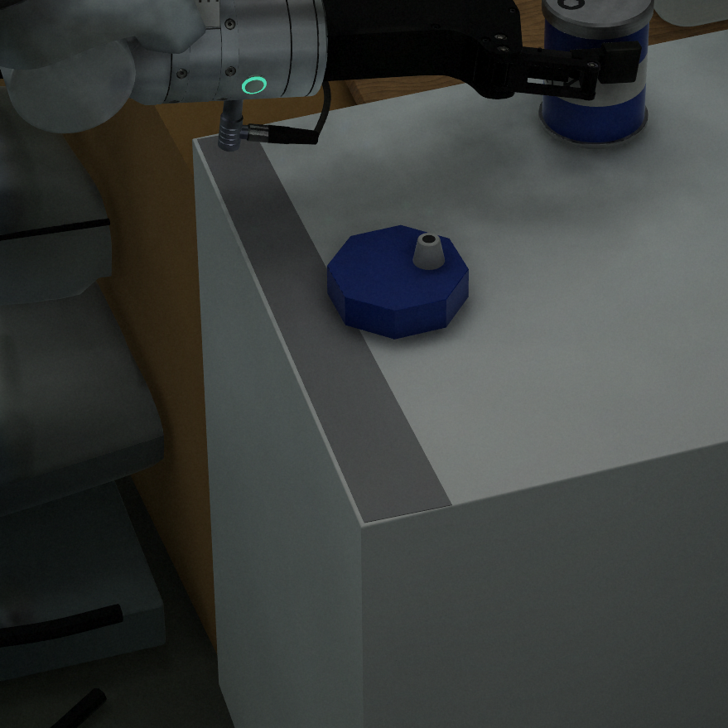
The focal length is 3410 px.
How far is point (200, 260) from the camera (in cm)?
169.0
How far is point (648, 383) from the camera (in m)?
1.51
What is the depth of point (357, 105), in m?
1.67
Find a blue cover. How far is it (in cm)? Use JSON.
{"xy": [388, 275], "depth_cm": 153.9}
